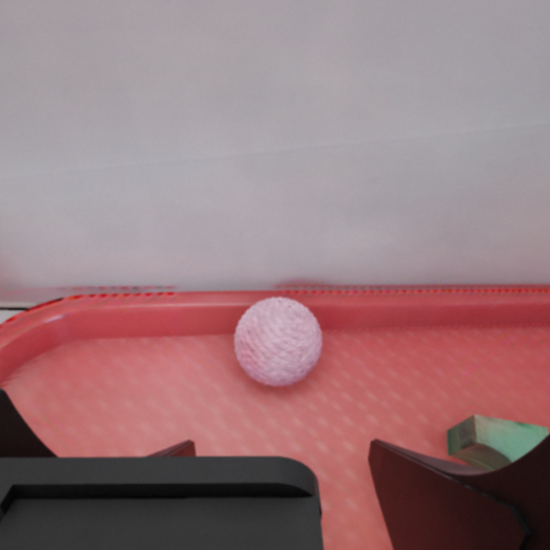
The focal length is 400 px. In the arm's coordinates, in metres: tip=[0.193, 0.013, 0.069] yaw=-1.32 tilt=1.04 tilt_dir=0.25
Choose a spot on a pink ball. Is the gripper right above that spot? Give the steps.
Pink ball: pixel (261, 340)
Where the gripper would land: (281, 458)
Error right in the image ≈ -0.008 m
Error up in the image ≈ 0.040 m
Image right, in the arm's axes = (cos(yaw), sin(yaw)) = (cos(-1.32), sin(-1.32)) = (0.248, -0.969)
Image up, in the arm's axes = (-sin(yaw), cos(yaw)) = (0.969, 0.248)
Move = error right × image right + error up × image up = -0.008 × (0.248, -0.969) + 0.040 × (0.969, 0.248) = (0.037, 0.018) m
New position = tip + move = (0.193, 0.013) + (0.037, 0.018) = (0.230, 0.031) m
Distance to move = √(0.037² + 0.018²) = 0.041 m
Lined up (within 0.02 m)? 0.041 ≥ 0.02, so no
